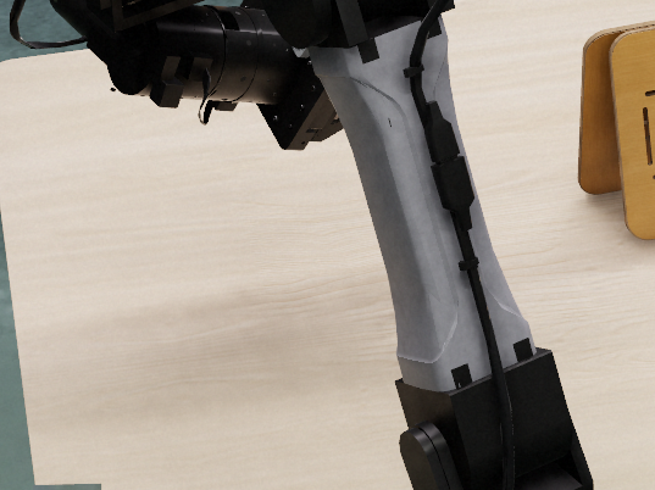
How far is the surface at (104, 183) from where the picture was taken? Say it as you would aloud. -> eight feet
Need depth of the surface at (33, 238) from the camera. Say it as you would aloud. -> eight feet
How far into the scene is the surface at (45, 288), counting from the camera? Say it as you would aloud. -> eight feet
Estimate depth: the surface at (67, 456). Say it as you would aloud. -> seven feet
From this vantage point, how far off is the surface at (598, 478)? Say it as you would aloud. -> seven feet
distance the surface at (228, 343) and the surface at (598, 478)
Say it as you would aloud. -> one foot
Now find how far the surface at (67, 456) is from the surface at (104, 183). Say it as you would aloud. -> one foot
